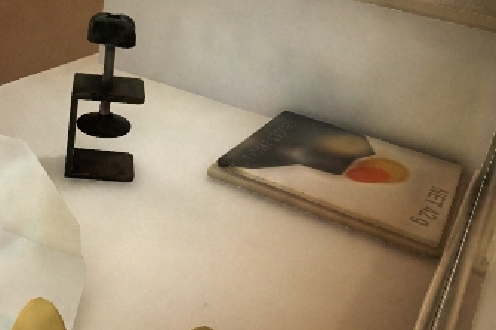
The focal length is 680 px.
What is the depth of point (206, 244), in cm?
47.6
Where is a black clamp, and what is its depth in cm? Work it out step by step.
Location: (111, 89)
Opposite edges: (99, 180), (116, 15)
Size in the image = sqrt((116 - 99)^2 + (180 - 15)^2) = 166 px
True size ≈ 12.8 cm
Distance = focal length * true size / size in the image = 680 * 12.8 / 166 = 52.4 cm
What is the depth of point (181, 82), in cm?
74.9
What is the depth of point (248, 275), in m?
0.449
